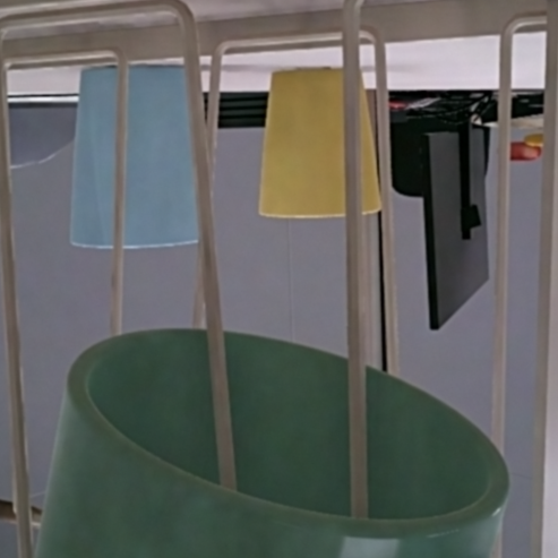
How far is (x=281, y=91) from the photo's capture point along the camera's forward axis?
0.589m

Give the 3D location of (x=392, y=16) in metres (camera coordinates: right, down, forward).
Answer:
(0.028, -0.064, 0.250)

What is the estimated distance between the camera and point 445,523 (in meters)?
0.126

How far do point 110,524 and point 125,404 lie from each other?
0.041 metres

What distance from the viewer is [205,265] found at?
168mm

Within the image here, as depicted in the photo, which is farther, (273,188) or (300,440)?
(273,188)

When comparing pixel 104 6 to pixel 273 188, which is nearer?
pixel 104 6

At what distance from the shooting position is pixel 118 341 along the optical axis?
0.527ft

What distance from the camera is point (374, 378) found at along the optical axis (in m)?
0.175

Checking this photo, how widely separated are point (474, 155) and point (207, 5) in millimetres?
1834

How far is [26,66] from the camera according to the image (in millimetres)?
313

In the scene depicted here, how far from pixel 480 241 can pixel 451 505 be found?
6.452ft

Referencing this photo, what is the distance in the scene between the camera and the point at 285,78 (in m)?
0.586

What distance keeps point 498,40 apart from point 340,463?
10.58 inches

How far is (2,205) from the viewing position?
0.611 feet

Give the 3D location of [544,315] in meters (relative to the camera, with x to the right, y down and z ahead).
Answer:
(0.043, 0.006, 0.169)

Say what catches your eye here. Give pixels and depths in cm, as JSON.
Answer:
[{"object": "screen", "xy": [460, 219], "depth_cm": 187.3}]

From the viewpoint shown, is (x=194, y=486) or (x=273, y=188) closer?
(x=194, y=486)
